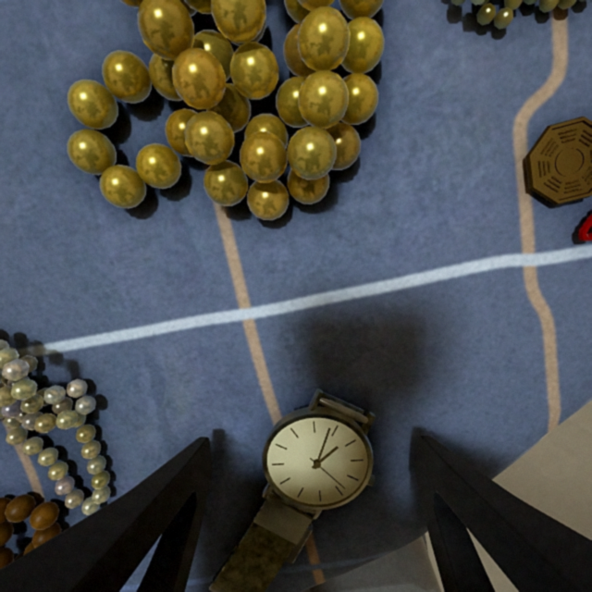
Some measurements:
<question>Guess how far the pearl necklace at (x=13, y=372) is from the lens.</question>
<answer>Roughly 9 cm.</answer>
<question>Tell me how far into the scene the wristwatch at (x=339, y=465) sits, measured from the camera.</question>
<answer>Estimated at 10 cm.</answer>
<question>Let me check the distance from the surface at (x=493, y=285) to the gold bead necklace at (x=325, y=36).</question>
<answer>Roughly 8 cm.</answer>
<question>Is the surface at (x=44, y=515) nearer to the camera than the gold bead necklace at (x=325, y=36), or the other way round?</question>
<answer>The gold bead necklace at (x=325, y=36) sits closer.</answer>
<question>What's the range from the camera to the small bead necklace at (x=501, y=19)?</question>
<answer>The depth is 8 cm.</answer>
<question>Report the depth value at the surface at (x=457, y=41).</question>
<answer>9 cm or so.</answer>
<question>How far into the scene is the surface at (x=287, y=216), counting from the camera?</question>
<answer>The camera is 10 cm from the surface at (x=287, y=216).</answer>
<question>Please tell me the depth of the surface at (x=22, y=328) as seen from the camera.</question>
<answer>Maybe 11 cm.</answer>
